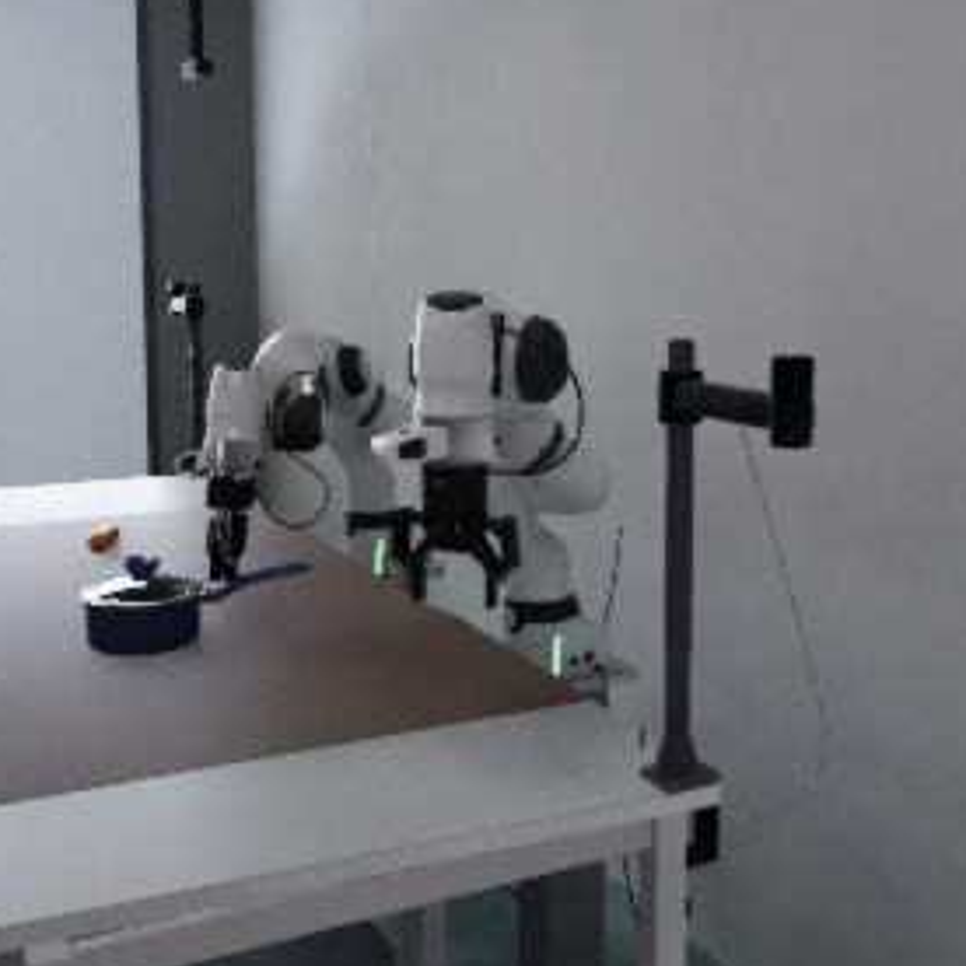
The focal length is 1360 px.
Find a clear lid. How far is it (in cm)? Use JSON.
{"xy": [152, 589], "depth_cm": 202.7}
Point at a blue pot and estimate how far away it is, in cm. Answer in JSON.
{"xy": [183, 614], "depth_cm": 203.2}
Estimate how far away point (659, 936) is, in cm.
153.4
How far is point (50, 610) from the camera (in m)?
2.257
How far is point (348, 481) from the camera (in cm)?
294.5
